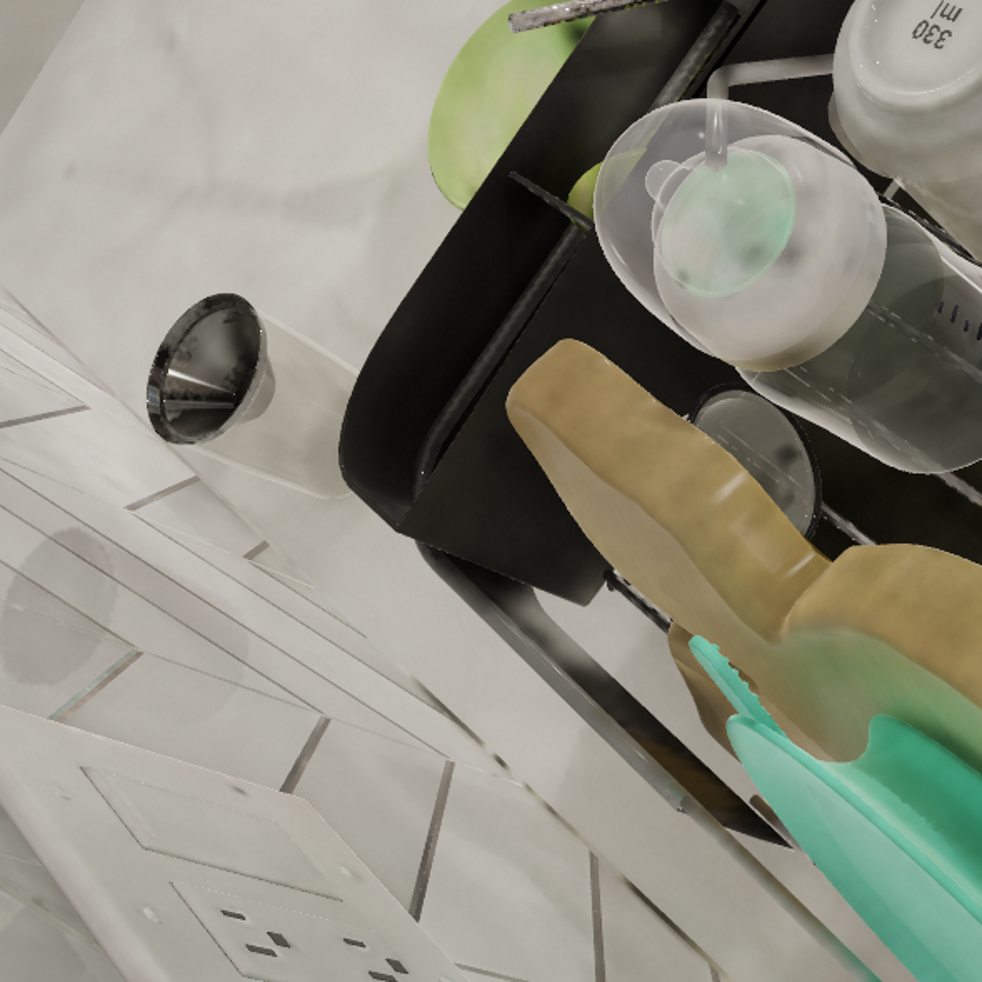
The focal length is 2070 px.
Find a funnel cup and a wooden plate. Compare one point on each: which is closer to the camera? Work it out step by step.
Funnel cup: at (230, 367), depth ≈ 85.8 cm
Wooden plate: at (829, 676), depth ≈ 49.0 cm
Comparison: 49.0 < 85.8
Closer to the camera: wooden plate
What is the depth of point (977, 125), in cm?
55.9
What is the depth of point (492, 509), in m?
0.642
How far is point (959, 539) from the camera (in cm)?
67.3
